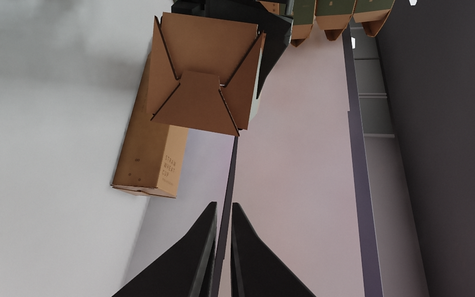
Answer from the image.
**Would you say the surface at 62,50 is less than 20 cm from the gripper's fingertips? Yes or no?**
No.

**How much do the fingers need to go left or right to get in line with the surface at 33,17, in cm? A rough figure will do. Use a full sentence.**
Compared with the fingertips, the surface at 33,17 sits off to the side by 17 cm left.

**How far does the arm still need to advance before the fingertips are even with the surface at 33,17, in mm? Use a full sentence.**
The surface at 33,17 lies ahead of the gripper tips, along the gripper axis, by 163 mm.

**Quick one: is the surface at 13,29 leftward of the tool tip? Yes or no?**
Yes.

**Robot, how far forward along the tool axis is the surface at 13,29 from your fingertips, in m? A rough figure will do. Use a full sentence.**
The approach-axis offset between the TCP and the surface at 13,29 is 0.14 m.

